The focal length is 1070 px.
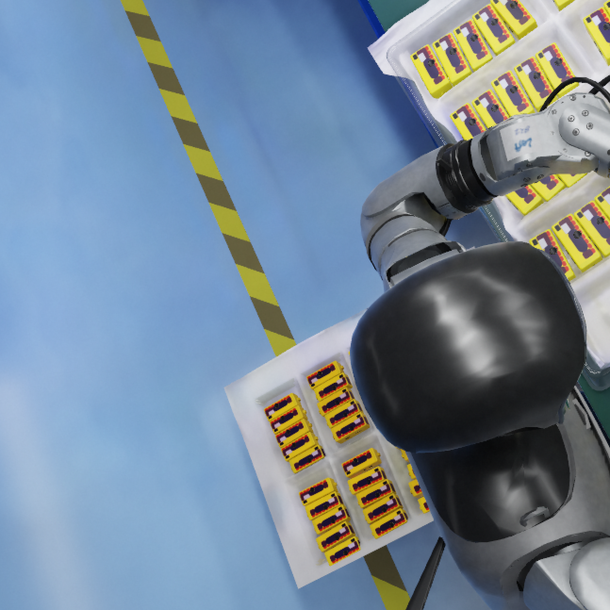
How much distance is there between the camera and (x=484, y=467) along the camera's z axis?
0.722 metres

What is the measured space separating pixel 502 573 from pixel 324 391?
107.6cm

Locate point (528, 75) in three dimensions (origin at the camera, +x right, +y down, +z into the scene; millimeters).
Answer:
(246, -250, 1183)

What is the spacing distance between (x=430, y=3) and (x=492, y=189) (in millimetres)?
395

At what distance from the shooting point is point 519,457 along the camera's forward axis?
2.384 ft

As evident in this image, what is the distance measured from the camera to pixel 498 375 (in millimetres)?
588

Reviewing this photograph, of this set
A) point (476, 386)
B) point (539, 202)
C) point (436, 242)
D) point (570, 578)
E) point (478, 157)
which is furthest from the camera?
point (539, 202)

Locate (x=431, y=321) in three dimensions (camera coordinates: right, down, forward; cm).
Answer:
(7.1, 1.0, 59.7)

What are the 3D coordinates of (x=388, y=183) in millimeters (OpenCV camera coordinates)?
(80, -114, 1019)

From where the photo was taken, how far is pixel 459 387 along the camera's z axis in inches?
23.20

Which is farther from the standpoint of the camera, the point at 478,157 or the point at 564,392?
the point at 478,157

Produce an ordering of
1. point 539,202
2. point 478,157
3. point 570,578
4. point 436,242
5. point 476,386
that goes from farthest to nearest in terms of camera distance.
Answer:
1. point 539,202
2. point 478,157
3. point 436,242
4. point 570,578
5. point 476,386

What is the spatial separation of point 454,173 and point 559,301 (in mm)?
383

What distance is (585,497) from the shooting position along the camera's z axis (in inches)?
28.73

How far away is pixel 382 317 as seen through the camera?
0.619 meters

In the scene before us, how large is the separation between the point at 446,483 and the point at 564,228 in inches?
17.95

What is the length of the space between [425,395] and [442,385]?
0.45 inches

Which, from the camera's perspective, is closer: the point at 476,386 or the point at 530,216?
the point at 476,386

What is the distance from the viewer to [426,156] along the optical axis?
1006 mm

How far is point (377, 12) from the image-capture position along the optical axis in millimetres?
1328

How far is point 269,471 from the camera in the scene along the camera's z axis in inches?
70.77

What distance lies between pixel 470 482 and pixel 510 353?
0.171 m
